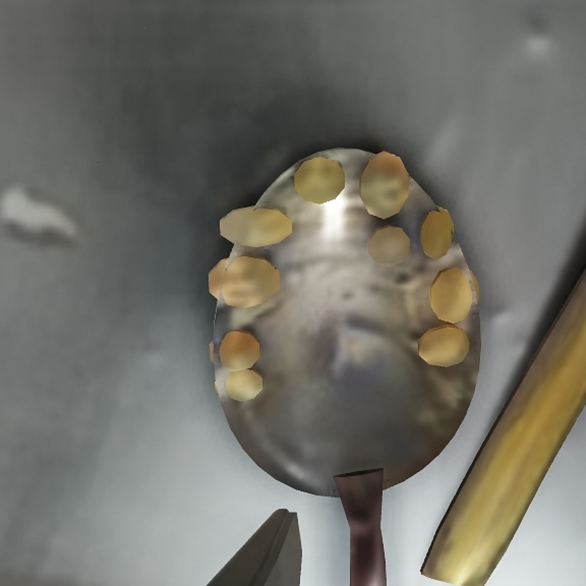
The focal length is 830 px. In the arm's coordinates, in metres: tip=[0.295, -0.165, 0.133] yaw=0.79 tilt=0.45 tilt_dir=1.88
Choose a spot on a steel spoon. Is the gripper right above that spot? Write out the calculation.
Steel spoon: pixel (299, 335)
Going straight down, the gripper lands at: (383, 387)
Gap right in the picture ≈ -0.015 m
Gap up in the picture ≈ 0.012 m
Picture right, in the arm's axes = (cos(yaw), sin(yaw)) = (cos(0.79), sin(0.79)) = (0.704, 0.710)
Picture up, in the arm's axes = (-sin(yaw), cos(yaw)) = (-0.710, 0.704)
Move = gap right × picture right + gap up × picture up = -0.015 × (0.704, 0.710) + 0.012 × (-0.710, 0.704) = (-0.019, -0.002) m
Target = tip + move = (0.295, -0.165) + (-0.019, -0.002) = (0.276, -0.167) m
Length of the move = √((-0.019)² + (-0.002)²) = 0.019 m
Lined up (within 0.02 m)? 0.019 < 0.02, so yes
